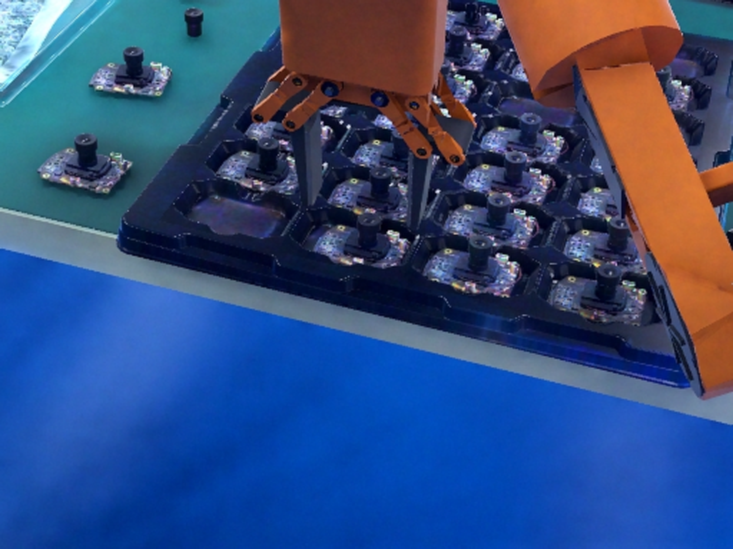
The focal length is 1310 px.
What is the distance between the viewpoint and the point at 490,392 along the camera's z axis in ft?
6.00

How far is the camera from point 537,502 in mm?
1675

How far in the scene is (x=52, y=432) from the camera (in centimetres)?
172.3

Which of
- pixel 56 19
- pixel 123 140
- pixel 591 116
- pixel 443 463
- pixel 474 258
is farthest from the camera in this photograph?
pixel 443 463

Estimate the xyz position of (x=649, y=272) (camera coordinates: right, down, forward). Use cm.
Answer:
(10.2, -0.1, 47.4)

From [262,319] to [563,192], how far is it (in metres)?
1.10

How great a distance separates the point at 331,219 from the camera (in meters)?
0.83

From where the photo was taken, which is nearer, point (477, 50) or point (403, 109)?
point (403, 109)

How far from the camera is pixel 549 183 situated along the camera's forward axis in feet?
2.88

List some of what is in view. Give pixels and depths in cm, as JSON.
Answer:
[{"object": "circuit board", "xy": [142, 77], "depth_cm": 95.2}]

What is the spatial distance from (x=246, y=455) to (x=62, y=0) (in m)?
0.82

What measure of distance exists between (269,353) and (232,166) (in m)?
1.02

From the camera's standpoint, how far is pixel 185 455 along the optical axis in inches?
67.12

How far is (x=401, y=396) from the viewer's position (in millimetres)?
1813

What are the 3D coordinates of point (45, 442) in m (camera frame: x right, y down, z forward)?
(-0.420, 0.220, 1.709)

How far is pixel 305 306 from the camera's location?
0.81 meters

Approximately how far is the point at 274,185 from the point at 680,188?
1.431 feet

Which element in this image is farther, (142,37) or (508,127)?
(142,37)
